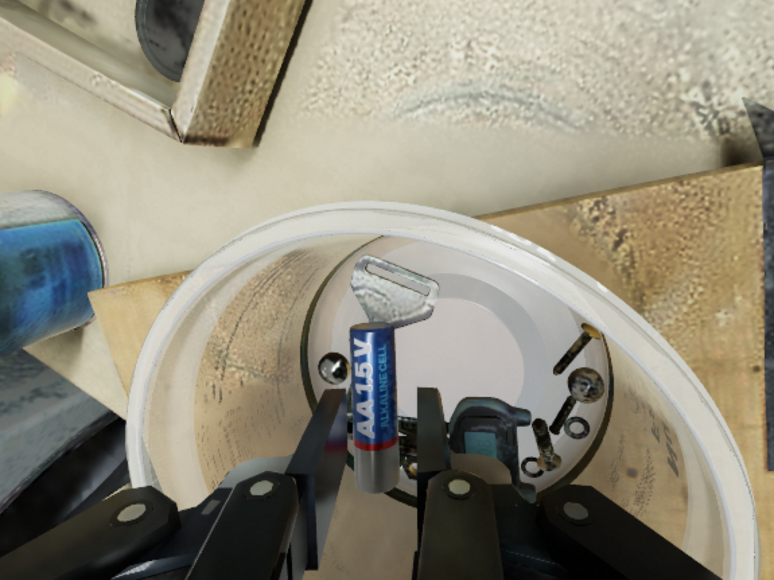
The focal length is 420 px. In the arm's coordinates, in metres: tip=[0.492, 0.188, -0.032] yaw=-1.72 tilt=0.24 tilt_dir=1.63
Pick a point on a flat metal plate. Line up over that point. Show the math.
Flat metal plate: at (369, 288)
Spot straight below the gripper: (392, 406)
Offset right in the image ≈ -0.011 m
Offset up in the image ≈ 0.033 m
Image right, in the arm's axes = (cos(yaw), sin(yaw)) = (cos(-1.72), sin(-1.72)) = (-0.149, -0.989)
Image up, in the arm's axes = (-sin(yaw), cos(yaw)) = (0.989, -0.149)
Move = offset right · image right + offset up · image up = -0.011 · (-0.149, -0.989) + 0.033 · (0.989, -0.149) = (0.034, 0.006) m
New position = tip + move = (0.492, 0.188) + (0.034, 0.006) = (0.526, 0.194) m
Length of the move = √(0.034² + 0.006²) = 0.035 m
Already lined up (within 0.02 m)? 0.035 ≥ 0.02, so no
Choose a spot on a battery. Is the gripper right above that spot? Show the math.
Battery: at (373, 353)
Spot straight below the gripper: (392, 406)
Offset right in the image ≈ -0.005 m
Offset up in the image ≈ 0.018 m
Image right, in the arm's axes = (cos(yaw), sin(yaw)) = (cos(-1.72), sin(-1.72)) = (-0.149, -0.989)
Image up, in the arm's axes = (-sin(yaw), cos(yaw)) = (0.989, -0.149)
Move = offset right · image right + offset up · image up = -0.005 · (-0.149, -0.989) + 0.018 · (0.989, -0.149) = (0.019, 0.002) m
New position = tip + move = (0.492, 0.188) + (0.019, 0.002) = (0.511, 0.190) m
Length of the move = √(0.019² + 0.002²) = 0.019 m
Lined up (within 0.02 m)? 0.019 < 0.02, so yes
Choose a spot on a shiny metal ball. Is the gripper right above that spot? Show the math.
Shiny metal ball: at (329, 364)
Spot straight below the gripper: (392, 406)
Offset right in the image ≈ -0.026 m
Offset up in the image ≈ 0.005 m
Image right, in the arm's axes = (cos(yaw), sin(yaw)) = (cos(-1.72), sin(-1.72)) = (-0.149, -0.989)
Image up, in the arm's axes = (-sin(yaw), cos(yaw)) = (0.989, -0.149)
Move = offset right · image right + offset up · image up = -0.026 · (-0.149, -0.989) + 0.005 · (0.989, -0.149) = (0.009, 0.025) m
New position = tip + move = (0.492, 0.188) + (0.009, 0.025) = (0.501, 0.213) m
Length of the move = √(0.009² + 0.025²) = 0.027 m
Lined up (within 0.02 m)? 0.027 ≥ 0.02, so no
